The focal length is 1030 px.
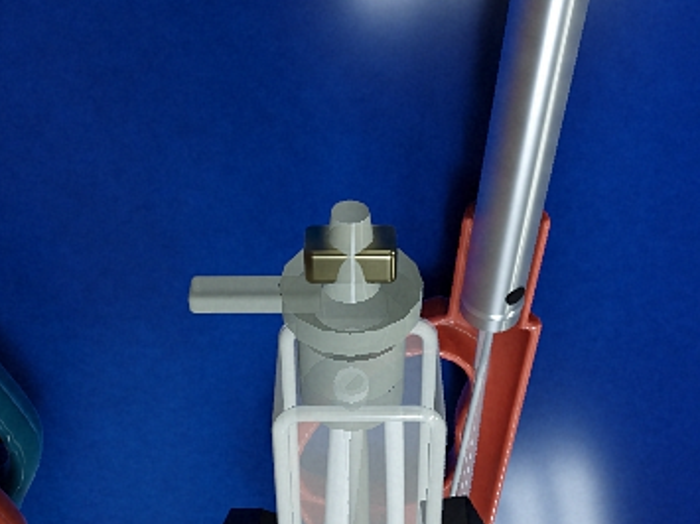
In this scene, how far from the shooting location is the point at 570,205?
14.6cm

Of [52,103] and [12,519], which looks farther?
[12,519]

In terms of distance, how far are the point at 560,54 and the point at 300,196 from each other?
44 millimetres

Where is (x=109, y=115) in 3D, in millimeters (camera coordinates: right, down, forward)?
(-31, -19, 133)

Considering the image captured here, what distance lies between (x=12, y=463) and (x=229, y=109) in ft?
0.231

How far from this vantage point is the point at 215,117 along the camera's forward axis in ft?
0.437

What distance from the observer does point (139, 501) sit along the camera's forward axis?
19.2cm

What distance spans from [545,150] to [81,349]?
82mm

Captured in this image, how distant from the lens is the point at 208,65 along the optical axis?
0.128 meters

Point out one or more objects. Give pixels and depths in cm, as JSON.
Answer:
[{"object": "silver nozzle tube", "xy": [537, 81], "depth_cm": 11.6}]

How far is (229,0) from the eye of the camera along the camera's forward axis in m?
0.122

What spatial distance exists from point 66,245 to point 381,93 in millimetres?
52

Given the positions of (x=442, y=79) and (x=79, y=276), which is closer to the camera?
(x=442, y=79)

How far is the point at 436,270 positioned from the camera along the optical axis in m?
0.154

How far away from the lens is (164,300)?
6.16 inches

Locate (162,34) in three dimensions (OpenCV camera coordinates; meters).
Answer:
(-0.023, -0.028, 0.124)

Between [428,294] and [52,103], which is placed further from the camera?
[428,294]

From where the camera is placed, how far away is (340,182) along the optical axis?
141 millimetres
